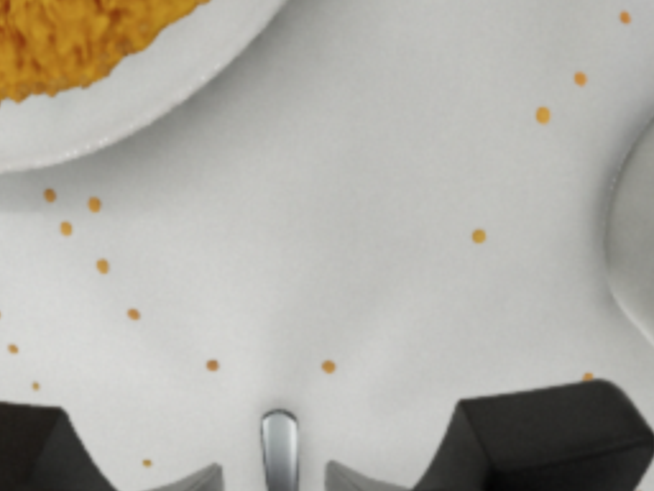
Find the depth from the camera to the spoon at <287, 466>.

Approximately 6.7 inches.

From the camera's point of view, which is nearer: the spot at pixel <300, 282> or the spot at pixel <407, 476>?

The spot at pixel <300, 282> is in front.

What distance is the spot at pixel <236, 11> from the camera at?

It's about 4.0 inches away.

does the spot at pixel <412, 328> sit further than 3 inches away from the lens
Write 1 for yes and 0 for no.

1

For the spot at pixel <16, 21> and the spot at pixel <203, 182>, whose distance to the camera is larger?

My answer is the spot at pixel <203, 182>.

